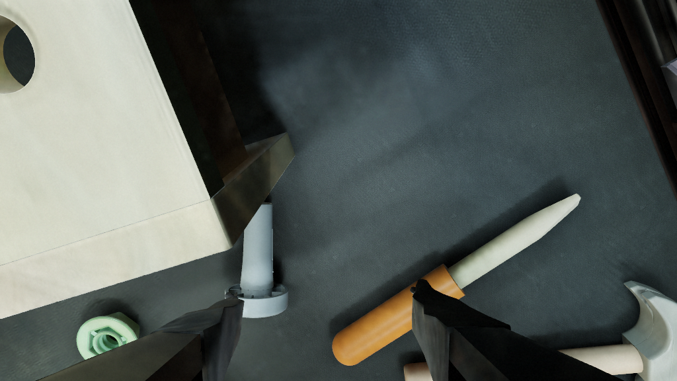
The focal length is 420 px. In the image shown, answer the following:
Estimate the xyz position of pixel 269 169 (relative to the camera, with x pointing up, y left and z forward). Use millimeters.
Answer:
(8, 25, 155)

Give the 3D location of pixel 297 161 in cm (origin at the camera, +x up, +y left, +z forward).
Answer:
(1.5, 2.2, 22.2)

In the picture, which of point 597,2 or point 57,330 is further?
point 57,330

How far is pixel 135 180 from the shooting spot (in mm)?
93

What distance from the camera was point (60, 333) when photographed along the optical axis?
0.249m

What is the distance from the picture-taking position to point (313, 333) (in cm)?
24.8

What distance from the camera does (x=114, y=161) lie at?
0.302ft

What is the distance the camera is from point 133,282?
0.240 metres

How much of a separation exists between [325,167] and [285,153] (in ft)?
0.109

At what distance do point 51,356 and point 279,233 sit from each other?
16.0 cm

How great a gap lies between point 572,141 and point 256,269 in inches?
6.88

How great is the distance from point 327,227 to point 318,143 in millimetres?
46

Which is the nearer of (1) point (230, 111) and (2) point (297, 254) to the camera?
(1) point (230, 111)

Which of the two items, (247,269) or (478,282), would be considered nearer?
(247,269)

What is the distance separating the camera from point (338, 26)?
0.204 m

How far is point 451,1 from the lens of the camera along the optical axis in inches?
7.92

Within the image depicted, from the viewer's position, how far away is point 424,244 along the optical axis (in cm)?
23.3
